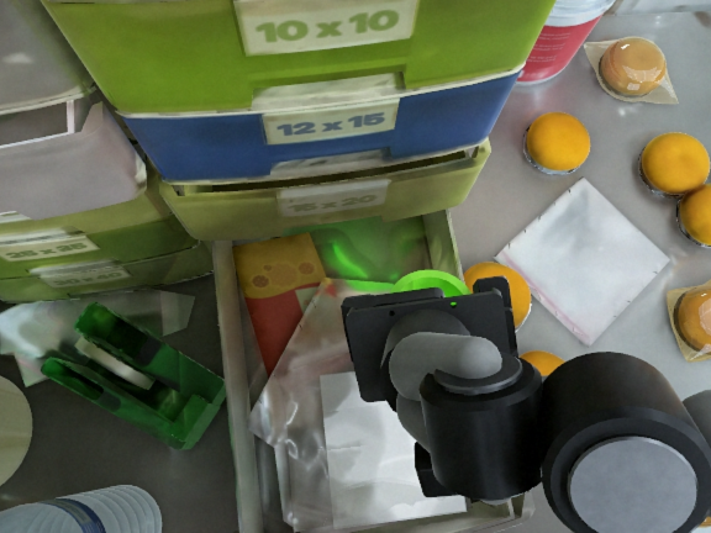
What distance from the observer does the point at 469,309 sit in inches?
14.78

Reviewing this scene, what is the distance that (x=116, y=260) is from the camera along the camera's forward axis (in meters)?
0.618

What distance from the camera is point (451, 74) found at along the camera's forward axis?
13.80 inches

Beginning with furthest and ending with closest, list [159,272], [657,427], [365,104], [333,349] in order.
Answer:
[159,272] → [333,349] → [365,104] → [657,427]

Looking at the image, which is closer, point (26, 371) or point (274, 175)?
point (274, 175)

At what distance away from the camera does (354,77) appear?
33.4cm

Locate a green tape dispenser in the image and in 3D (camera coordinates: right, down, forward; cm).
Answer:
[152,388], at (-22.6, 13.6, 66.7)

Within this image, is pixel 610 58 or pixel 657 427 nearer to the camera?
pixel 657 427

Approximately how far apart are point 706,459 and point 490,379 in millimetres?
87

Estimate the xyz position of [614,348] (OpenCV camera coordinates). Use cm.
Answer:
(31.5, 10.0, 71.7)

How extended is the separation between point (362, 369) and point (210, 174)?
6.97 inches

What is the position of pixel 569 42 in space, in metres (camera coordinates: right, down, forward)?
(0.265, -0.277, 0.731)

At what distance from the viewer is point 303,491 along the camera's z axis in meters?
0.520

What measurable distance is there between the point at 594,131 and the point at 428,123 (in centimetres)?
48.8

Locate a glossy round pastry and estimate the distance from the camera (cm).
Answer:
(632, 67), 78.5 cm

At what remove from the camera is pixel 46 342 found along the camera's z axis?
27.58 inches

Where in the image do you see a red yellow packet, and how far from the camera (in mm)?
(275, 267), 608 mm

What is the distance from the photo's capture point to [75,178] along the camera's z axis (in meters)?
0.384

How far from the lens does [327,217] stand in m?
0.500

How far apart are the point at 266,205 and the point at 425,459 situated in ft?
0.719
